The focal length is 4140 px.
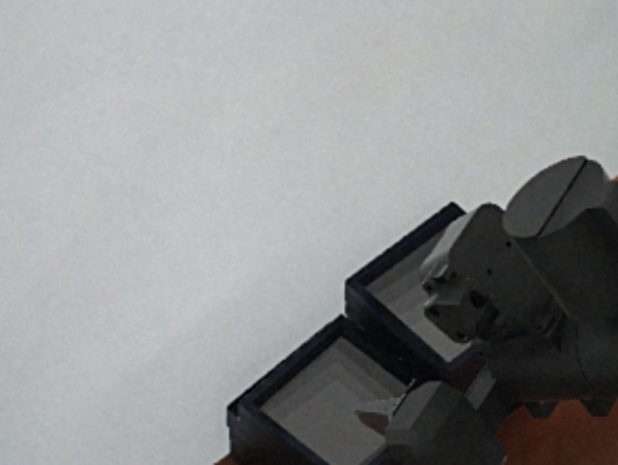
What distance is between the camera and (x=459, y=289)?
6.809 ft

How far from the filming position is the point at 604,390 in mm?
2083

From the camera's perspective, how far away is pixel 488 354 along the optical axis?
2112mm

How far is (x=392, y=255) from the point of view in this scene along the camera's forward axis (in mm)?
2465

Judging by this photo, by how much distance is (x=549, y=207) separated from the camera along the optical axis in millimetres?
2026

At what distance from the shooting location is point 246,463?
248.4cm

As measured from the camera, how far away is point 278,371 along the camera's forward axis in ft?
7.999

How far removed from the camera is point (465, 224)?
2097mm

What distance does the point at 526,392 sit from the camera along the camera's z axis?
2122 millimetres
